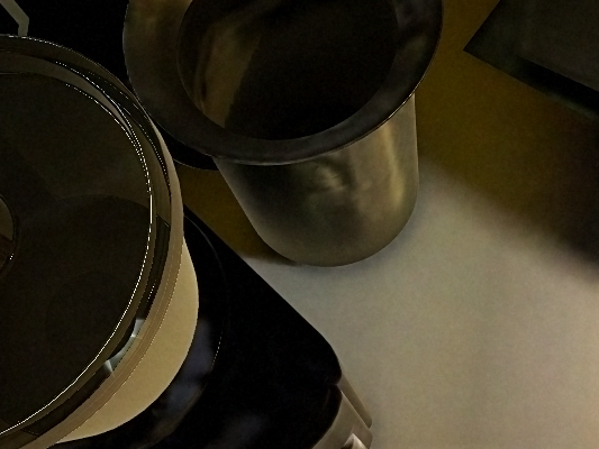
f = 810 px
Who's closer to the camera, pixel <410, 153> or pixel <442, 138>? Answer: It looks like pixel <410, 153> is nearer.
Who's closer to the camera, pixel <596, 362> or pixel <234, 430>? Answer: It looks like pixel <234, 430> is nearer.
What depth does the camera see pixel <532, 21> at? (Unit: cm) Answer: 44 centimetres.
